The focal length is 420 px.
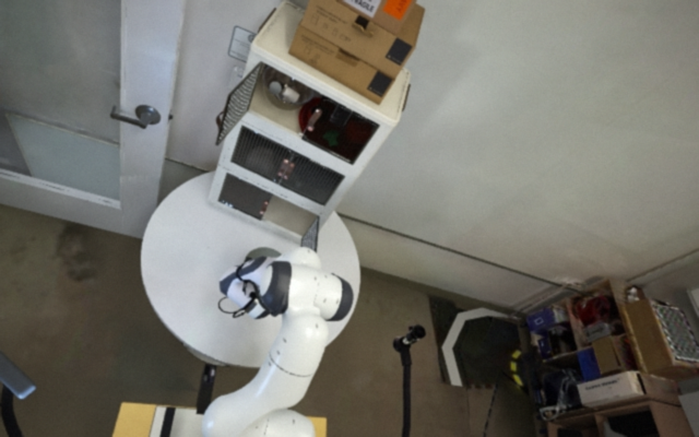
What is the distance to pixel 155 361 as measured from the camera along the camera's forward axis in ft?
6.72

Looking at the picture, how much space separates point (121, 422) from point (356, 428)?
4.697ft

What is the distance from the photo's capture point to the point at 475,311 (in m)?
3.07

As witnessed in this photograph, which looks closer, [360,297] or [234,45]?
[234,45]

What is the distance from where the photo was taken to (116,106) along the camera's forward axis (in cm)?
153.9

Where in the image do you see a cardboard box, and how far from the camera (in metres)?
(348,35), 1.132 metres

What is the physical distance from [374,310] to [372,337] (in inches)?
6.88

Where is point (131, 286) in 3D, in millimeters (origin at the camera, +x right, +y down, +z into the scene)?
(-1128, 353, 2181)

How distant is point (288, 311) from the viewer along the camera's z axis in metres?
0.89

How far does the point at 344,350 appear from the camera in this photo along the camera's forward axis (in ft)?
8.18

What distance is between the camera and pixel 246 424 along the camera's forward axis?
0.88 meters

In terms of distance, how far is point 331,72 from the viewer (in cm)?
122.8

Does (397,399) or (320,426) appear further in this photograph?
(397,399)

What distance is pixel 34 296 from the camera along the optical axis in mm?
1978

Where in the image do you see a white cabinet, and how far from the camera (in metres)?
(267, 166), 1.540 metres

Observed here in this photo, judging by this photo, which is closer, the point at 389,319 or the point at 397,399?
the point at 397,399

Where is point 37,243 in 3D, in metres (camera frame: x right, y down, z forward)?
(-1.557, 0.123, 2.103)

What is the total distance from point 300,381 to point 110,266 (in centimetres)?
174.6

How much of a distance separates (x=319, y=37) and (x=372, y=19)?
0.16 m
